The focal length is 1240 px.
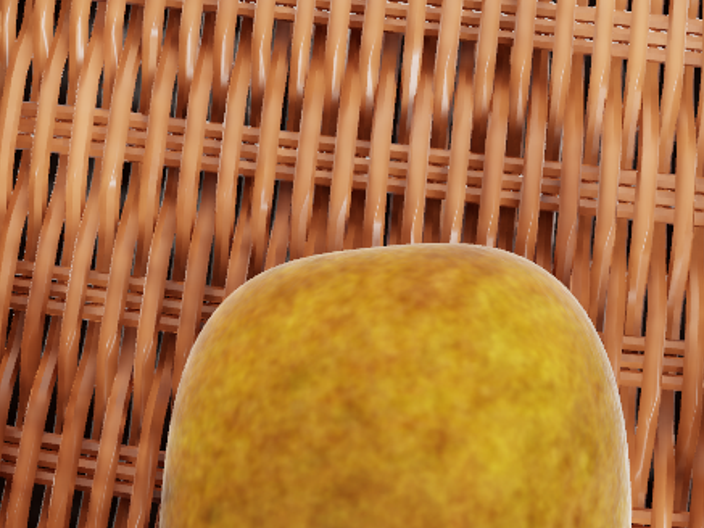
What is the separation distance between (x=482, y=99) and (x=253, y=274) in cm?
4.1

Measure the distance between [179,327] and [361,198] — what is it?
31 millimetres

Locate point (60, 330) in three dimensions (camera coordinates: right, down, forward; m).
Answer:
(-0.041, 0.009, 0.174)

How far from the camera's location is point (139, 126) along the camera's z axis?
0.582ft

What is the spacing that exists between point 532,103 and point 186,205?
0.05 m

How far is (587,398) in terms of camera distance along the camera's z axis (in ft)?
0.44

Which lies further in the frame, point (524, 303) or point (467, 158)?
point (467, 158)

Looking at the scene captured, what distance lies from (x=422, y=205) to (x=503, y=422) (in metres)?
0.05

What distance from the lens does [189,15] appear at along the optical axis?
177mm

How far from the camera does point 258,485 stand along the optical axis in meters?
0.13

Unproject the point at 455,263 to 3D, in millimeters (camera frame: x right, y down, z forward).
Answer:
(11, 0, 135)

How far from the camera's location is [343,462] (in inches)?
4.93

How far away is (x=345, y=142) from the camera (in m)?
0.17

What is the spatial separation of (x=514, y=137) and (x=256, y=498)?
0.07m

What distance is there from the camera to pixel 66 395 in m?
0.17

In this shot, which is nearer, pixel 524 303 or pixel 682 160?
pixel 524 303

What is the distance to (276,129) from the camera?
174 mm

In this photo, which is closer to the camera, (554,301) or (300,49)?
(554,301)

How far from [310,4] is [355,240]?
3.5cm

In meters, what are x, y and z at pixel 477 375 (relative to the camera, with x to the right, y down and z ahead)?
(0.013, 0.012, 0.127)

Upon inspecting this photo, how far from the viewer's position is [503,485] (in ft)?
0.41
